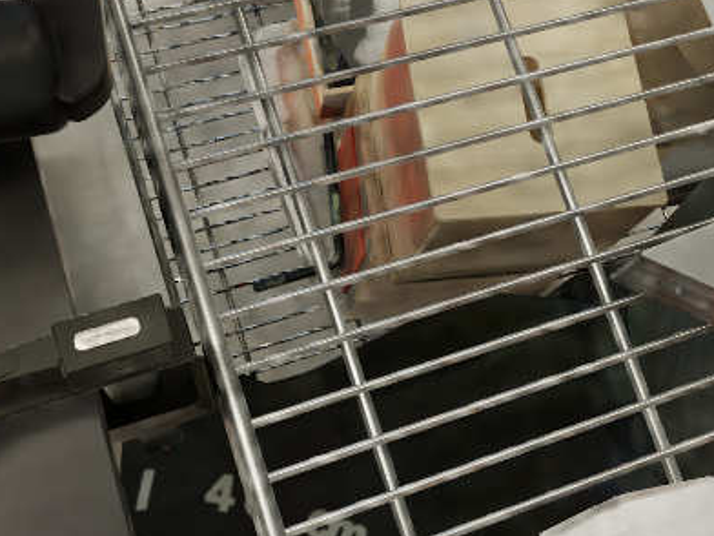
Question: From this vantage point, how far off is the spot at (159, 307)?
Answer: About 31.8 cm

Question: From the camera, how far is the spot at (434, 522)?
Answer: About 69.3 cm

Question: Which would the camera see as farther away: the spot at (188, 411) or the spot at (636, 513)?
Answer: The spot at (188, 411)

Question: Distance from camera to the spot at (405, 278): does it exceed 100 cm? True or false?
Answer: False

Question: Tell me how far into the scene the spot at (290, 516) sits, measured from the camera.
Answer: About 69.0 cm

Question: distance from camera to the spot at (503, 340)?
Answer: About 41.2 cm

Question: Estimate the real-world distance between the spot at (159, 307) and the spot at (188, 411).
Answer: About 11.4 cm

